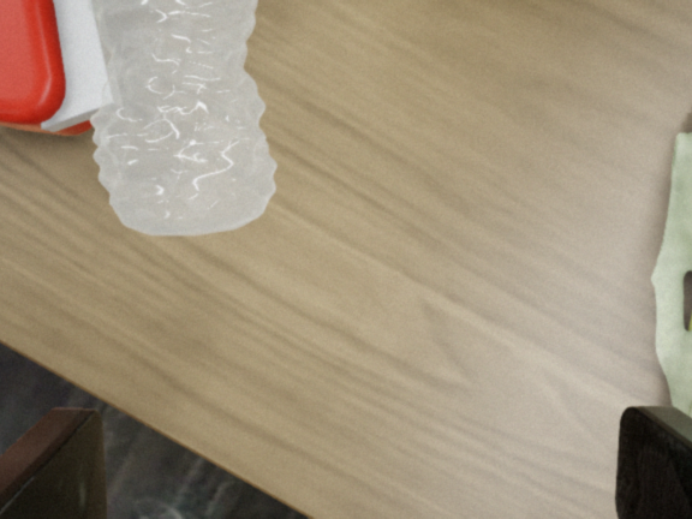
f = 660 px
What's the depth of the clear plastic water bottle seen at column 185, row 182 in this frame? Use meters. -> around 0.215 m
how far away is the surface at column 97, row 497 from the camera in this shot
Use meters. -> around 0.102 m
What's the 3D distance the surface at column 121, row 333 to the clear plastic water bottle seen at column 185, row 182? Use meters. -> around 0.098 m
